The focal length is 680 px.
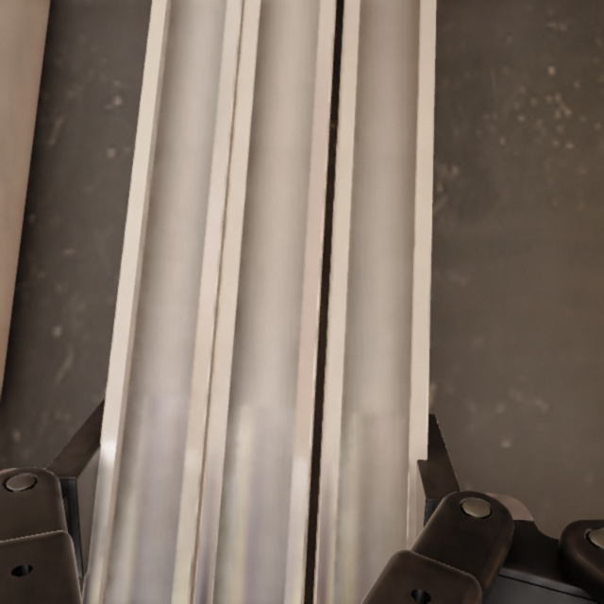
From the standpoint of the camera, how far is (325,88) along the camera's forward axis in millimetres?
148

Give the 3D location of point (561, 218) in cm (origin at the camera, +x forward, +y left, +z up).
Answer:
(22.4, -8.5, 2.8)

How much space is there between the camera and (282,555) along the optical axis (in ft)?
0.458

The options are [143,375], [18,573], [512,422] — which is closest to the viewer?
[18,573]

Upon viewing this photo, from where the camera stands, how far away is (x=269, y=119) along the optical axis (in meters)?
0.160

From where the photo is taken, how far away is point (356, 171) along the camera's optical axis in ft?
0.514

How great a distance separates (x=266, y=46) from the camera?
16.4 cm

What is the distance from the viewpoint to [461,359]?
0.214m

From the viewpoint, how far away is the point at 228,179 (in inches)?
5.81

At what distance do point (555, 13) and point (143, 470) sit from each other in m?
0.203

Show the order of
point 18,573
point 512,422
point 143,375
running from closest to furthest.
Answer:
point 18,573 → point 143,375 → point 512,422

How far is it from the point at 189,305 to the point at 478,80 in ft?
0.451

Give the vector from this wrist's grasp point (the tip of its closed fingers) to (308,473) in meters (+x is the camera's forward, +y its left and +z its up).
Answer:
(-0.032, -0.009, -0.002)

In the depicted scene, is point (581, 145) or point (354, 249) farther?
point (581, 145)

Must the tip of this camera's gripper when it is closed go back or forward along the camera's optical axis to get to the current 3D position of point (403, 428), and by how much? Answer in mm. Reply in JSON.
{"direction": "back", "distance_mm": 19}

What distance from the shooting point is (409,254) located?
0.500 feet

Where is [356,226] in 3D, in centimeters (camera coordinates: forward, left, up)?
(15.4, -1.2, 1.7)

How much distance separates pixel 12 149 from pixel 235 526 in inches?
4.97

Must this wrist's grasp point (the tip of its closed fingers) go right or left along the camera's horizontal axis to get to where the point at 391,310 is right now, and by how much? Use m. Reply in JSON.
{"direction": "right", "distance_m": 0.027}

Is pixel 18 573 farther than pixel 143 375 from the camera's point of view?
No

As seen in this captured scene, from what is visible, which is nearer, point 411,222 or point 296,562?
point 296,562

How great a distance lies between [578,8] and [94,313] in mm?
193

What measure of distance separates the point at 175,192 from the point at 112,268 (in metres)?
0.062

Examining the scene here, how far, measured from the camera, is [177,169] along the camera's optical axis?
0.518 ft

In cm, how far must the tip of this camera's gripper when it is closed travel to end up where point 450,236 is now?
9.5

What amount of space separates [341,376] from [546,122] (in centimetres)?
14.1

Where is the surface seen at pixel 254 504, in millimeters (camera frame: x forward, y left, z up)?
(142, 10, -42)
